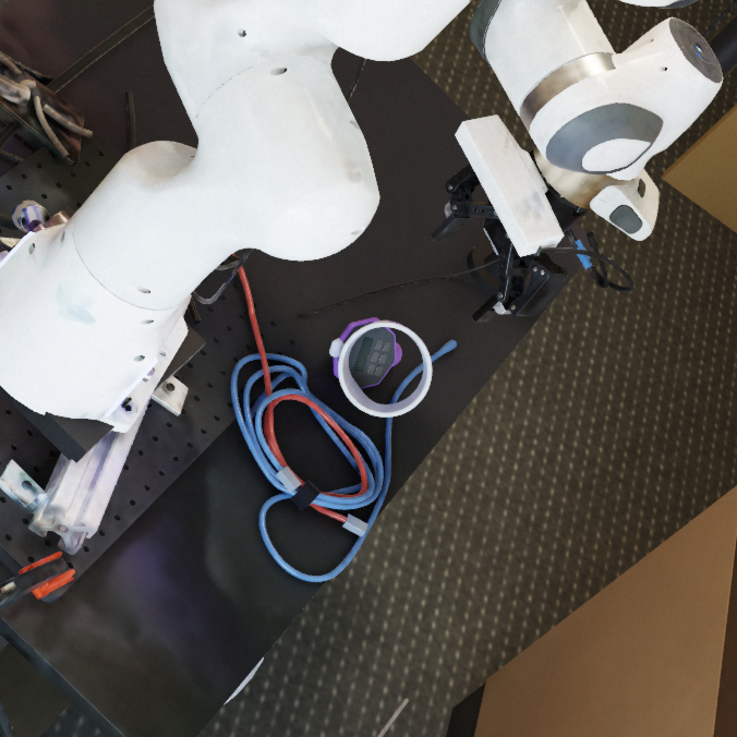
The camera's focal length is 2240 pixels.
Determine the physical width of the toy seen at (367, 340). I need it in feet. Reply in plain English. I'd say 0.3 feet.
In this picture, how far from the camera is the toy seen at (367, 340)? I need it in feet. Reply in plain English. The depth is 7.1 feet.
